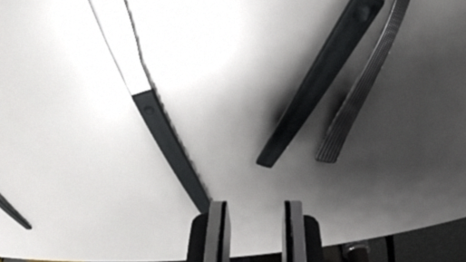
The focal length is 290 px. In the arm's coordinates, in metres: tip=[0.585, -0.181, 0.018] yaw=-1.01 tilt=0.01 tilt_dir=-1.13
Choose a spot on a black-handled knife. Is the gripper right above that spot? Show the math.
Black-handled knife: pixel (151, 111)
Going straight down, the gripper lands at: (256, 134)
Offset right in the picture ~ -0.055 m
Offset up in the picture ~ 0.019 m
Picture right, in the arm's axes = (cos(yaw), sin(yaw)) = (cos(-1.01), sin(-1.01)) = (0.532, -0.847)
Picture up, in the arm's axes = (-sin(yaw), cos(yaw)) = (0.847, 0.532)
Move = offset right * picture right + offset up * picture up = -0.055 * (0.532, -0.847) + 0.019 * (0.847, 0.532) = (-0.013, 0.057) m
Goal = tip + move = (0.585, -0.181) + (-0.013, 0.057) = (0.572, -0.124) m
Distance to move = sqrt((-0.013)**2 + 0.057**2) = 0.058 m
Lined up (within 0.02 m)? 0.058 >= 0.02, so no
